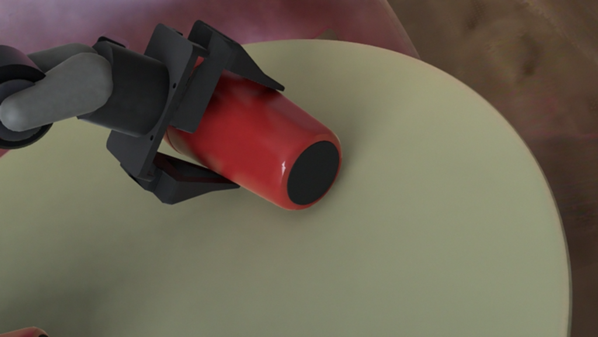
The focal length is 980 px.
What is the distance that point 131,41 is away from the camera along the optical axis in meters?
1.20

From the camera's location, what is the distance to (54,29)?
3.835 ft

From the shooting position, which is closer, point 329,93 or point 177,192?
point 177,192

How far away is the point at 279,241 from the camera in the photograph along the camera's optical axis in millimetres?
724

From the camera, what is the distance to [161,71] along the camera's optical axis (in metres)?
0.68

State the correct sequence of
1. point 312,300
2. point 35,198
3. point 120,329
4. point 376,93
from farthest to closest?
1. point 35,198
2. point 376,93
3. point 120,329
4. point 312,300

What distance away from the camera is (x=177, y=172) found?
28.46 inches

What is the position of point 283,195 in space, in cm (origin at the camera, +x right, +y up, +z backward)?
(-1.1, -1.9, -69.9)

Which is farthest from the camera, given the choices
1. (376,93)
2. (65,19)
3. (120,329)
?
(65,19)

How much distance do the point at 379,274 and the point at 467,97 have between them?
168 millimetres

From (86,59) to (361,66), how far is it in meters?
0.26

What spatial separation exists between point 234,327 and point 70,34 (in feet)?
1.99

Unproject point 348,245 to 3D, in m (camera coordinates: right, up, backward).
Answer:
(0.035, -0.055, -0.697)

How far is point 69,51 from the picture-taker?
66.4 cm

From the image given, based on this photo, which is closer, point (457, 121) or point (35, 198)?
point (457, 121)

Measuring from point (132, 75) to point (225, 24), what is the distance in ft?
1.73

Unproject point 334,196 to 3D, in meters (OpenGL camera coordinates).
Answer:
(0.026, -0.021, -0.734)

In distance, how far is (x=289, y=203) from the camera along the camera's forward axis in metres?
0.71

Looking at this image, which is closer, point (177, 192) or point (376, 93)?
point (177, 192)

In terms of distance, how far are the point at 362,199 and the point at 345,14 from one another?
0.35 meters

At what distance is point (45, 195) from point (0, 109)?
256 mm

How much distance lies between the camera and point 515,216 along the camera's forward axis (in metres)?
0.66

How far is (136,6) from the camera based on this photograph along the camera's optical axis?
117.5 cm
